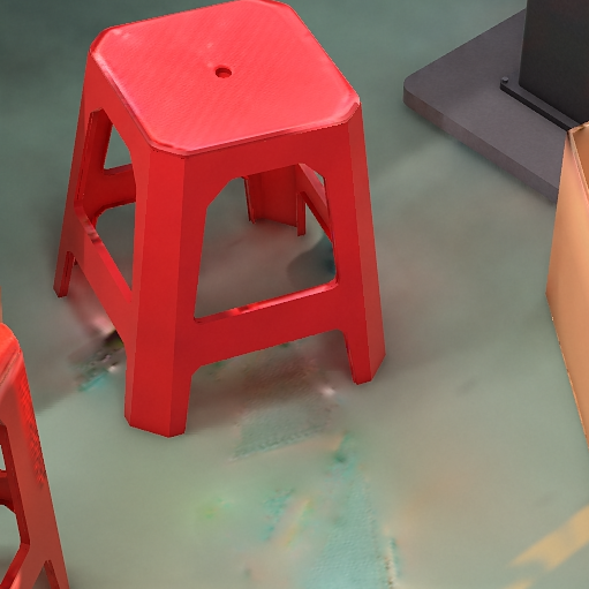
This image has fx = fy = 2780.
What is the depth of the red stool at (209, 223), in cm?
376.2
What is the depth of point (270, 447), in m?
3.793
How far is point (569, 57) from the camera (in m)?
4.230
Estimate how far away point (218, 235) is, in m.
4.116
